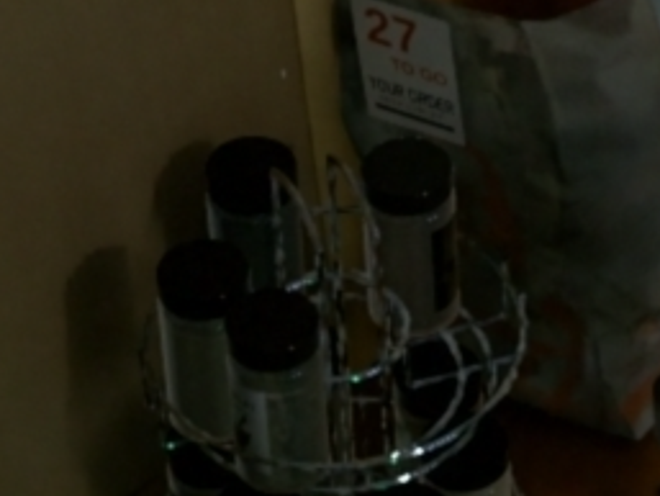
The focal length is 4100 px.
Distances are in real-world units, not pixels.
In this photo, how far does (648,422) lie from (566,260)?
11.6 centimetres

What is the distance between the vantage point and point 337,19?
198.8cm

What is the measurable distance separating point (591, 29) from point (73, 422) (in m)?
0.308

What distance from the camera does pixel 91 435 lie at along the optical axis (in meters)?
1.961

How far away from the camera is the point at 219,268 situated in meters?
1.842

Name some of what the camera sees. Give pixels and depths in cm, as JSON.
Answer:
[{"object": "spice jar", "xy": [301, 433], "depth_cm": 183.6}]

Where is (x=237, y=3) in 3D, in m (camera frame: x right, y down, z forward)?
(-0.044, -0.115, 1.929)

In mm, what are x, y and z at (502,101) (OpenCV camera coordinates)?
(82, -70, 1948)

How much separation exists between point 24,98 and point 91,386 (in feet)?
0.580

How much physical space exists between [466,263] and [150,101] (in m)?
0.218

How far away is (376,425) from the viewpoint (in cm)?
209.4

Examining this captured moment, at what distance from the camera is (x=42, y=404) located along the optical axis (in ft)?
6.310

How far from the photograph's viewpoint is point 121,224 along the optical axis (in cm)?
192.1

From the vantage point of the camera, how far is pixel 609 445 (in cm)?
207.5

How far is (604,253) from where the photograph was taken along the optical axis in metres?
2.013
